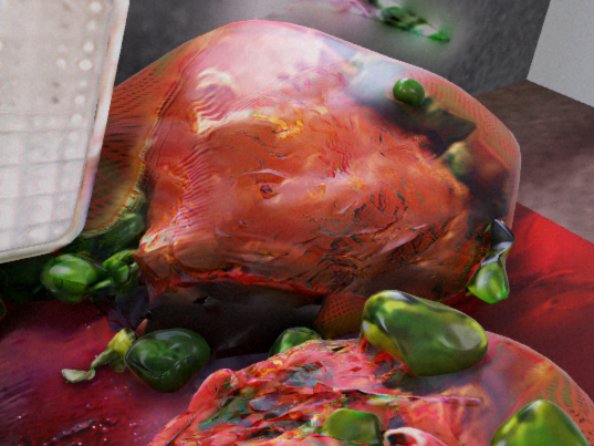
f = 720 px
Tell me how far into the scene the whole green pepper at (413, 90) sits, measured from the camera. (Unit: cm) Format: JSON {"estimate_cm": 110.2}
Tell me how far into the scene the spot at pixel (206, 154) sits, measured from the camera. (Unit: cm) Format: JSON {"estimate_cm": 94.0}
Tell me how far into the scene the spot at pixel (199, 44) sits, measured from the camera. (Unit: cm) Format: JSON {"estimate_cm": 111.2}
